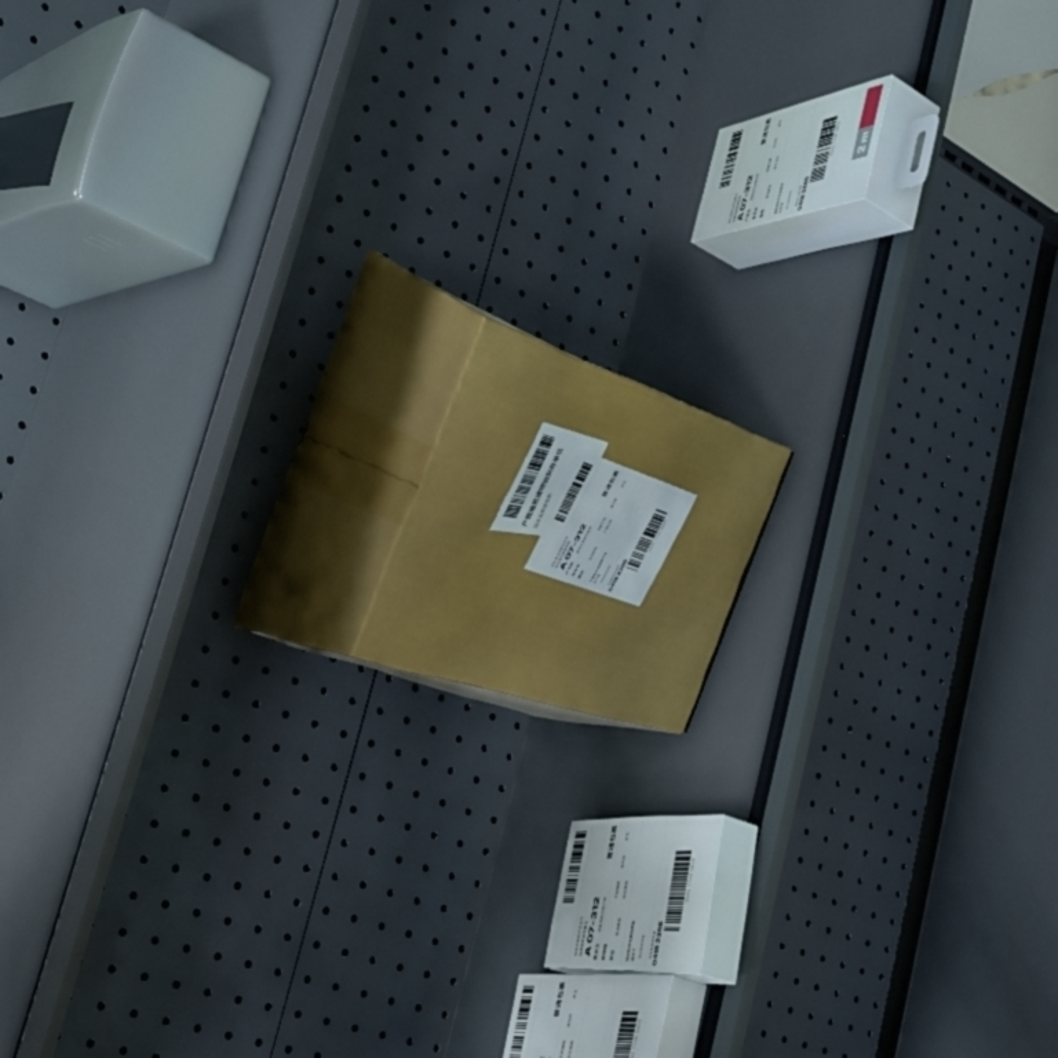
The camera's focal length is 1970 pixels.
Of the container at [166, 127] and the white box at [794, 172], which has the smaller depth? Reply in plain English.

That's the container.

what is distance of the brown parcel to the camera
Reply in plain English.

The brown parcel sits about 1.26 m away.

Could a parallel gripper set to 0.2 m close around the brown parcel?

no

